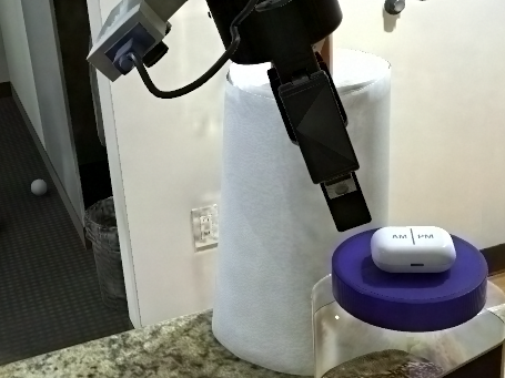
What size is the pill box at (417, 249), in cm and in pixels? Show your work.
Physical size ≈ 5.9 cm
Opposite edges: (370, 249), (454, 249)
Size in pixels = 454 − 370 = 84 px
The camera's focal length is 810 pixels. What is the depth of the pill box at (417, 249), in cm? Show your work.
Depth = focal length × physical size ÷ size in pixels = 810 × 5.9 ÷ 84 = 56.9 cm
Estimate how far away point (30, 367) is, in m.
0.812
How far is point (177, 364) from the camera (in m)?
0.797
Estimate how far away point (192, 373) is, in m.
0.782
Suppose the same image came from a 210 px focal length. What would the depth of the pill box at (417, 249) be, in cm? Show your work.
Depth = focal length × physical size ÷ size in pixels = 210 × 5.9 ÷ 84 = 14.8 cm
